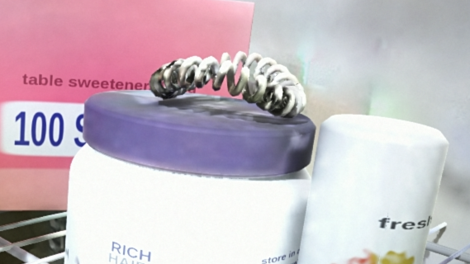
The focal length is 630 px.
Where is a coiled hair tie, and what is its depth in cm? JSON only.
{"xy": [192, 73], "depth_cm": 23.7}
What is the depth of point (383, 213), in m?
0.20
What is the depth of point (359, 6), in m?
0.46
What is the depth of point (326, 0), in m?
0.48
